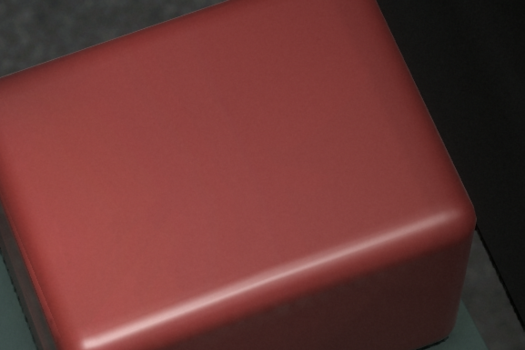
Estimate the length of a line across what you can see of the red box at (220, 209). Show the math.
Actual size ≈ 9.7 cm
Opposite edges: (12, 280), (440, 135)
Apparent size = √((440 − 12)² + (280 − 135)²) = 452 px
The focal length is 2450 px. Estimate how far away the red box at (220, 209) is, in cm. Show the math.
Depth = focal length × actual size ÷ apparent size = 2450 × 9.7 ÷ 452 = 52.6 cm
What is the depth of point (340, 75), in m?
0.54
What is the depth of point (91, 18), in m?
0.63
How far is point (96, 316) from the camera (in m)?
0.51
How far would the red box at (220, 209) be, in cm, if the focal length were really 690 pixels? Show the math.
Depth = focal length × actual size ÷ apparent size = 690 × 9.7 ÷ 452 = 14.8 cm
